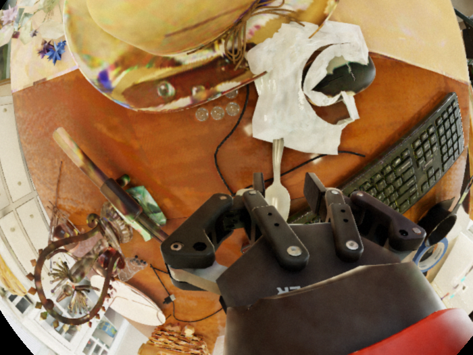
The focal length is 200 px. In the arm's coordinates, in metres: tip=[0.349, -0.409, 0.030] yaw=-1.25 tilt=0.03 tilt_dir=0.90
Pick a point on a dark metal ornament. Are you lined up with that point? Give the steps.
Dark metal ornament: at (117, 231)
Spot straight below the gripper: (275, 158)
Error right in the picture ≈ -0.248 m
Error up in the picture ≈ -0.128 m
Picture right, in the arm's axes = (cos(yaw), sin(yaw)) = (cos(-1.25), sin(-1.25)) = (0.315, -0.949)
Picture up, in the arm's axes = (-sin(yaw), cos(yaw)) = (0.949, 0.315)
Move = error right * picture right + error up * picture up = -0.248 * (0.315, -0.949) + (-0.128) * (0.949, 0.315) = (-0.200, 0.195) m
Target = tip + move = (0.349, -0.409) + (-0.200, 0.195) = (0.149, -0.214) m
Distance to move = sqrt((-0.200)^2 + 0.195^2) = 0.279 m
Lined up (within 0.02 m)? 0.279 >= 0.02, so no
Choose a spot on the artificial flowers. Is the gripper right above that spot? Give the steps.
Artificial flowers: at (50, 52)
Spot straight below the gripper: (275, 158)
Error right in the picture ≈ -0.378 m
Error up in the picture ≈ 0.189 m
Picture right, in the arm's axes = (cos(yaw), sin(yaw)) = (cos(-1.25), sin(-1.25)) = (0.315, -0.949)
Picture up, in the arm's axes = (-sin(yaw), cos(yaw)) = (0.949, 0.315)
Move = error right * picture right + error up * picture up = -0.378 * (0.315, -0.949) + 0.189 * (0.949, 0.315) = (0.060, 0.418) m
Target = tip + move = (0.349, -0.409) + (0.060, 0.418) = (0.409, 0.009) m
Distance to move = sqrt(0.060^2 + 0.418^2) = 0.422 m
Lined up (within 0.02 m)? 0.422 >= 0.02, so no
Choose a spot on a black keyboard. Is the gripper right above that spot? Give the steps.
Black keyboard: at (437, 134)
Spot straight below the gripper: (275, 158)
Error right in the picture ≈ 0.277 m
Error up in the picture ≈ 0.048 m
Picture right, in the arm's axes = (cos(yaw), sin(yaw)) = (cos(-1.25), sin(-1.25)) = (0.315, -0.949)
Picture up, in the arm's axes = (-sin(yaw), cos(yaw)) = (0.949, 0.315)
Move = error right * picture right + error up * picture up = 0.277 * (0.315, -0.949) + 0.048 * (0.949, 0.315) = (0.133, -0.248) m
Target = tip + move = (0.349, -0.409) + (0.133, -0.248) = (0.482, -0.657) m
Distance to move = sqrt(0.133^2 + (-0.248)^2) = 0.281 m
Lined up (within 0.02 m)? 0.281 >= 0.02, so no
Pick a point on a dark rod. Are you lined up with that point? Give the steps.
Dark rod: at (126, 202)
Spot straight below the gripper: (275, 158)
Error right in the picture ≈ -0.191 m
Error up in the picture ≈ -0.052 m
Picture right, in the arm's axes = (cos(yaw), sin(yaw)) = (cos(-1.25), sin(-1.25)) = (0.315, -0.949)
Picture up, in the arm's axes = (-sin(yaw), cos(yaw)) = (0.949, 0.315)
Move = error right * picture right + error up * picture up = -0.191 * (0.315, -0.949) + (-0.052) * (0.949, 0.315) = (-0.110, 0.165) m
Target = tip + move = (0.349, -0.409) + (-0.110, 0.165) = (0.239, -0.244) m
Distance to move = sqrt((-0.110)^2 + 0.165^2) = 0.198 m
Lined up (within 0.02 m)? 0.198 >= 0.02, so no
